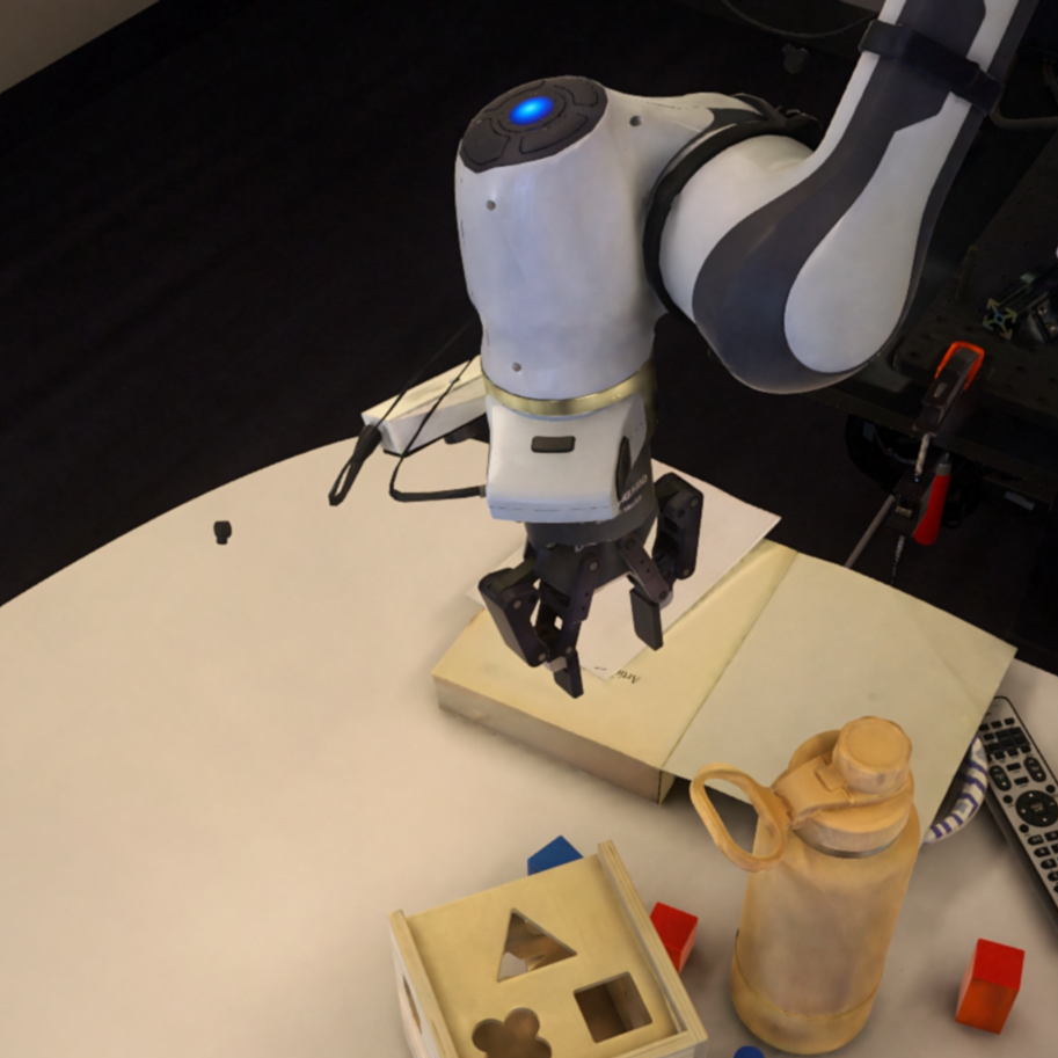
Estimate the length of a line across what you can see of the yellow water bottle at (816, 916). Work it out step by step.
Real span ≈ 8.8 cm
Edge pixels: (744, 895), (890, 938)
Apparent span = √((890 - 744)² + (938 - 895)²) = 152 px
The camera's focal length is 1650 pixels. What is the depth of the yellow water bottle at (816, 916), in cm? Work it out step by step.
Depth = focal length · real span / apparent span = 1650 · 8.8 / 152 = 95.5 cm
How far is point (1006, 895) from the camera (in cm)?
111.4
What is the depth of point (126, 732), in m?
1.208
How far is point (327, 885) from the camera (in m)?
1.119
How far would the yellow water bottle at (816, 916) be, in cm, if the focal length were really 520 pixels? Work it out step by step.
Depth = focal length · real span / apparent span = 520 · 8.8 / 152 = 30.1 cm
